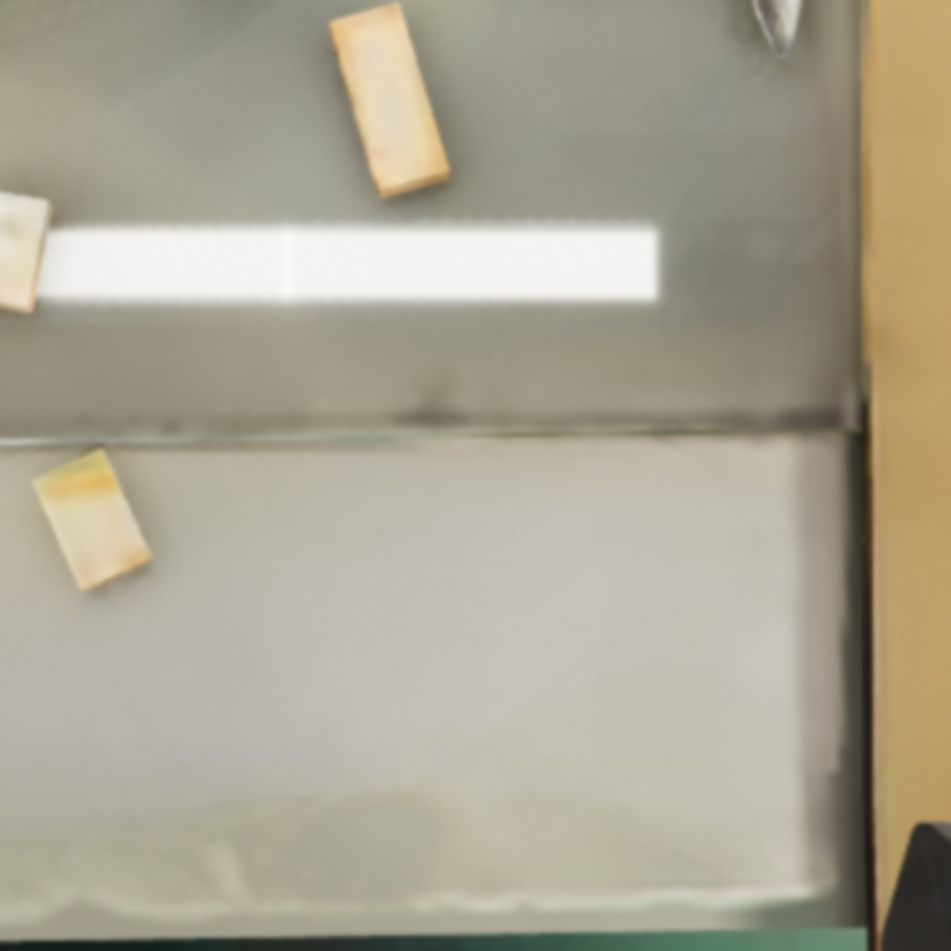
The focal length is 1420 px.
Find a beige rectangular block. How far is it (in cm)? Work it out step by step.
Position in the image: (102, 511)
Opposite edges: (67, 464), (117, 575)
Size in the image = √((117 - 67)² + (575 - 464)²) = 122 px
Actual size ≈ 1.9 cm
Distance = focal length × actual size / size in the image = 1420 × 1.9 / 122 = 22.1 cm
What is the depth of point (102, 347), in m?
0.225
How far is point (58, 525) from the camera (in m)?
0.224
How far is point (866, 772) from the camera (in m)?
0.217
